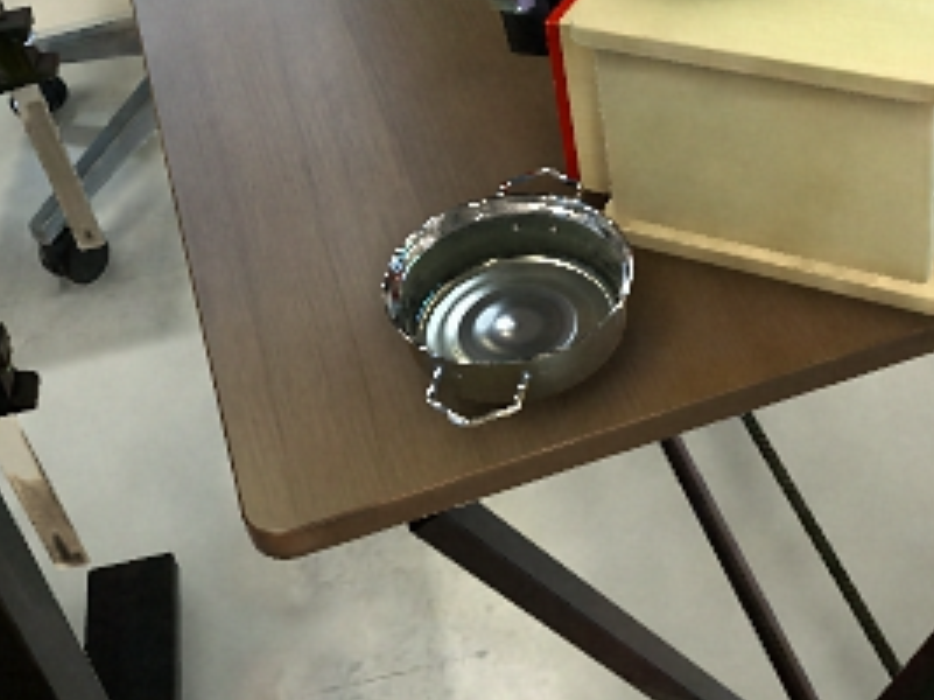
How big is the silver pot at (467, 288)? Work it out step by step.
Actual span: about 9.7 cm
Edges: (409, 341), (629, 244)
Span in the image = sqrt((629 - 409)^2 + (341 - 244)^2) = 240 px
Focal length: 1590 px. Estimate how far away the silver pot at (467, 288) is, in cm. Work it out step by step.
Depth = focal length * actual span / span in the image = 1590 * 9.7 / 240 = 64.3 cm
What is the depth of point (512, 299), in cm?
65.9
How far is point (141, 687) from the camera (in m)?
1.350
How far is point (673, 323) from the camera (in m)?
0.636
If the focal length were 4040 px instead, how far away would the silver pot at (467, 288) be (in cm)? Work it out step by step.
Depth = focal length * actual span / span in the image = 4040 * 9.7 / 240 = 163.3 cm
